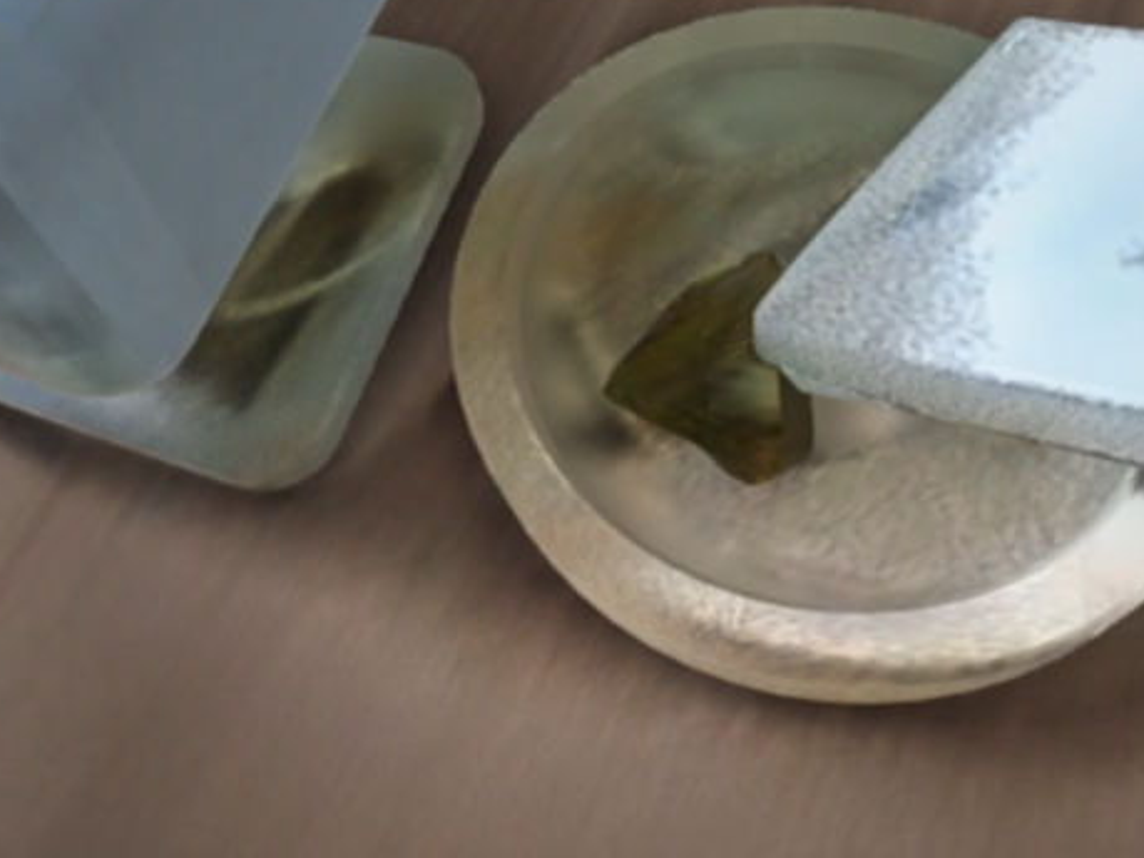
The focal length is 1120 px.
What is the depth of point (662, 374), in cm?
23.9
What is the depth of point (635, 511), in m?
0.25
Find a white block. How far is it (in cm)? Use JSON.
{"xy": [1090, 162], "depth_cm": 22.6}
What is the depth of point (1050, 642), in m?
0.21
